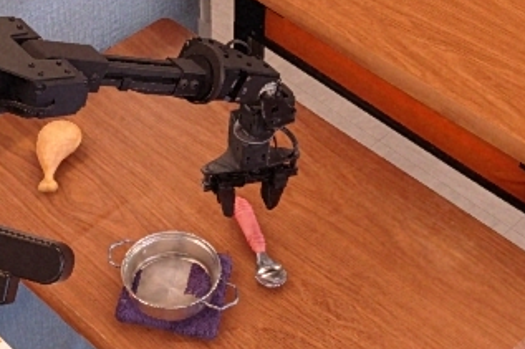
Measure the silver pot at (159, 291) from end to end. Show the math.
Real span ≈ 9.7 cm
Edges: (124, 286), (220, 264)
Apparent span = √((220 − 124)² + (286 − 264)²) = 98 px
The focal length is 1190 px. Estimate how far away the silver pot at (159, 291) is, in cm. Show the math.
Depth = focal length × real span ÷ apparent span = 1190 × 9.7 ÷ 98 = 117.8 cm
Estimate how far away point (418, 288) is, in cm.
121.2
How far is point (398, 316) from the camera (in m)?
1.189
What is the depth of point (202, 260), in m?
1.205
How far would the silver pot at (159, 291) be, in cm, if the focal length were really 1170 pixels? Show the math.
Depth = focal length × real span ÷ apparent span = 1170 × 9.7 ÷ 98 = 115.8 cm
